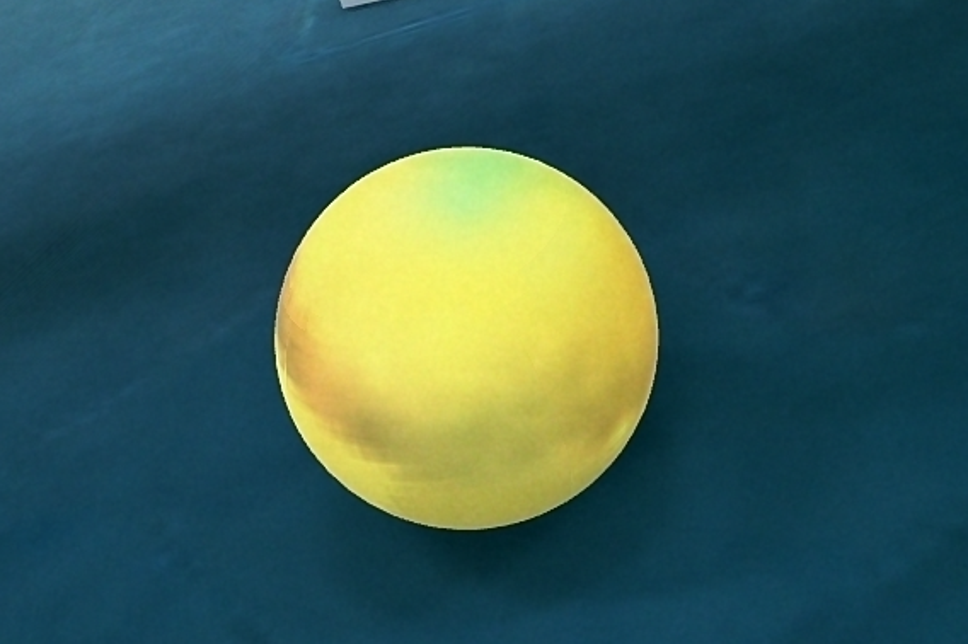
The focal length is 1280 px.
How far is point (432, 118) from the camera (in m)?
0.290
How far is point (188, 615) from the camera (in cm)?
18.5
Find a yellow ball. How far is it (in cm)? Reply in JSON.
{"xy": [500, 321], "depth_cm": 14.6}
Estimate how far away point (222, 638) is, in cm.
17.9
